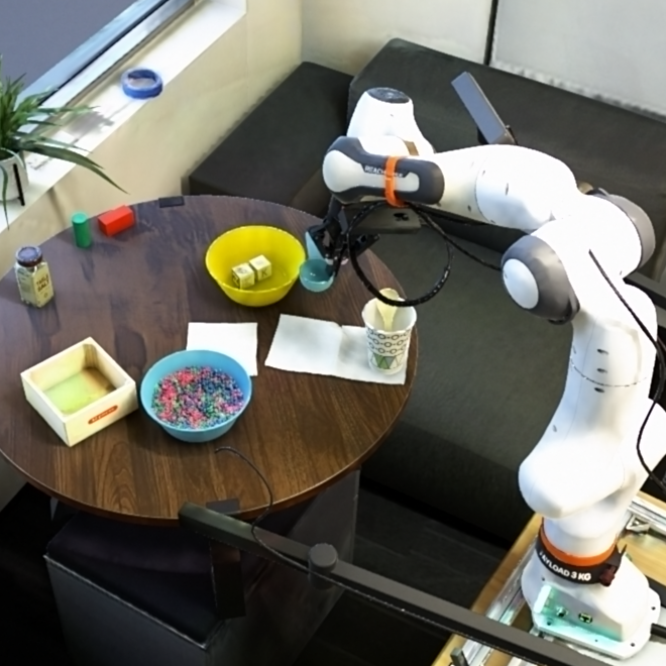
What's the depth of the yellow bowl at pixel (x=230, y=249) in this frame? (in m) Round it. 2.3 m
Where along the depth axis is the seasoning jar at pixel (x=35, y=286), counting from the camera? (in m) Round it. 2.2 m
How far does the cream wooden box at pixel (x=99, y=397) lie from the point of view of this shot? (in m) Round it. 2.0 m
Order the potted green plant at pixel (x=1, y=168) and the surface at (x=410, y=350) by distance to the camera: which is closest? the surface at (x=410, y=350)
How far is it from the yellow bowl at pixel (x=230, y=249) over to the seasoning jar at pixel (x=35, y=286)? (in m) Round it. 0.3 m
